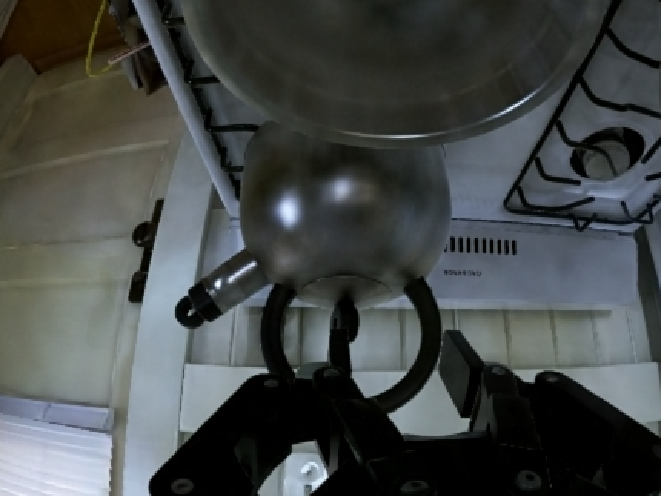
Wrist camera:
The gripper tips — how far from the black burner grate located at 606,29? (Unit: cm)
~29.8 cm
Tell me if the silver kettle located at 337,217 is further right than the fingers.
nope
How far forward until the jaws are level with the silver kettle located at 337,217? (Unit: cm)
~11.1 cm
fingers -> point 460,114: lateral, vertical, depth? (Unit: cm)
4.5 cm to the right, then 10.9 cm up, then 6.3 cm forward
